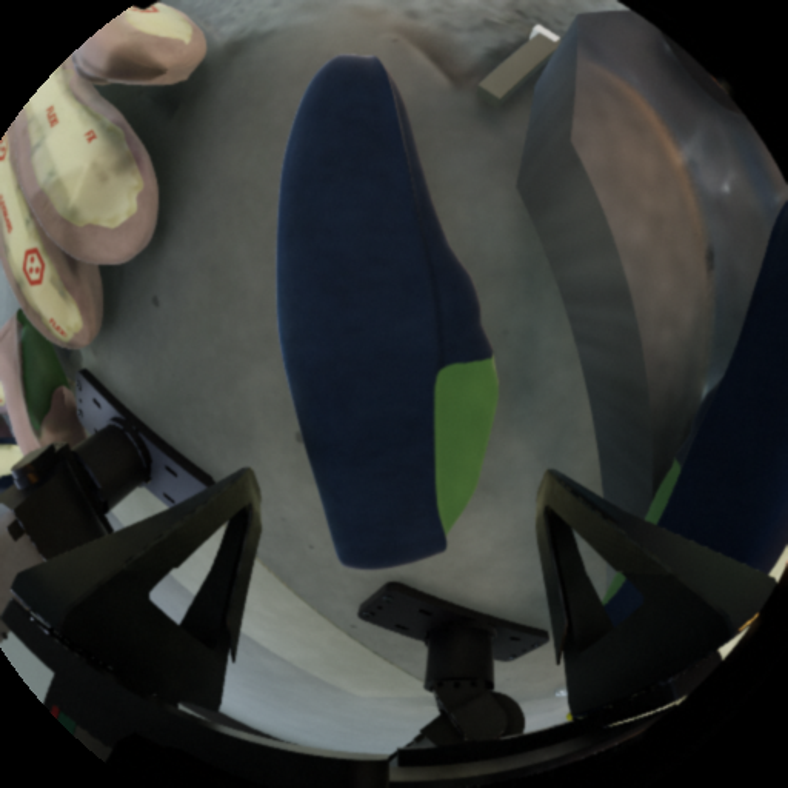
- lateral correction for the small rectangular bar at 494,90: Right
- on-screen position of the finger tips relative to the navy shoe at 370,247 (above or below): Below
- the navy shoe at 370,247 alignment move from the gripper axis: Left: 0.7 centimeters, up: 7.0 centimeters
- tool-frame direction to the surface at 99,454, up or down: Down
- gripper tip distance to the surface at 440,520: 6.0 centimeters
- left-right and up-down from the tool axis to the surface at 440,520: Right: 2.1 centimeters, down: 4.9 centimeters
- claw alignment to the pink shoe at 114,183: Left: 17.6 centimeters, up: 13.3 centimeters
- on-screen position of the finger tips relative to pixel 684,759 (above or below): Above
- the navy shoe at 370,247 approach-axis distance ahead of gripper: 1.5 centimeters
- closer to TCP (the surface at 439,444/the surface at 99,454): The surface at 439,444
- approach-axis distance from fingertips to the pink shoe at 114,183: 9.1 centimeters
